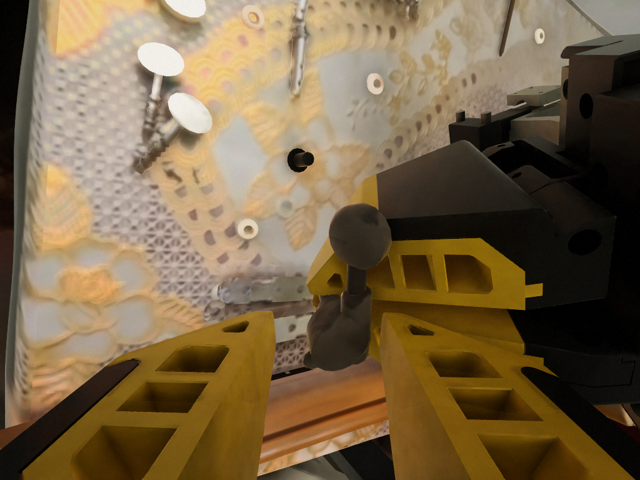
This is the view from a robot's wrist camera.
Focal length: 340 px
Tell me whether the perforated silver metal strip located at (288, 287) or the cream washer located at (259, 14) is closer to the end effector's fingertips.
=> perforated silver metal strip
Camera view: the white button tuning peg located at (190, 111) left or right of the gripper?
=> left
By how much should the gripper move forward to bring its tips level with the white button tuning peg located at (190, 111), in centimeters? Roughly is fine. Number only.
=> 10
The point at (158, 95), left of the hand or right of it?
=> left
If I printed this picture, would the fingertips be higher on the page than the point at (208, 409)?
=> yes
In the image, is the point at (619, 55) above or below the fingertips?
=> above
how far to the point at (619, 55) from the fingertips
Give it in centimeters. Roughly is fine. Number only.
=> 9
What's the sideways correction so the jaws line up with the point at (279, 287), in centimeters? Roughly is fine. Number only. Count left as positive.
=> 3
